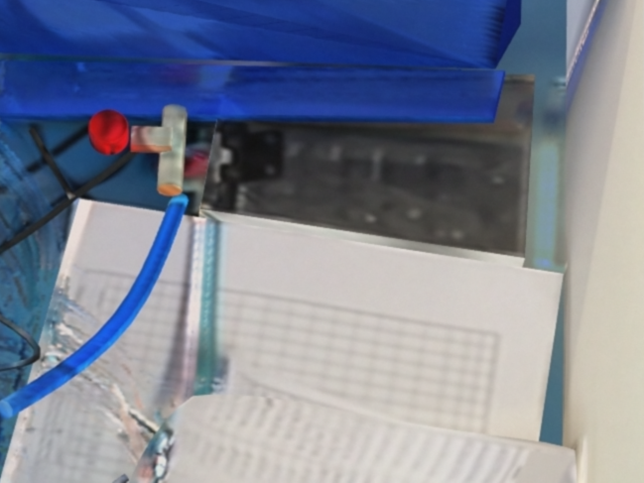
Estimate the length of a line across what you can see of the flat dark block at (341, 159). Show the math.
Physical size ≈ 15.1 cm
Edges: (210, 153), (529, 170)
Apparent size = √((529 - 210)² + (170 - 153)²) = 319 px
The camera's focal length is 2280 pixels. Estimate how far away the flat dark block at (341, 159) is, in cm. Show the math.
Depth = focal length × physical size / apparent size = 2280 × 15.1 / 319 = 107.9 cm
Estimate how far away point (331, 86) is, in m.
1.081
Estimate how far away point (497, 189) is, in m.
1.070
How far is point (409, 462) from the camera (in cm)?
99.4
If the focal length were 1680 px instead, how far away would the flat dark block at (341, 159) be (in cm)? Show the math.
Depth = focal length × physical size / apparent size = 1680 × 15.1 / 319 = 79.5 cm
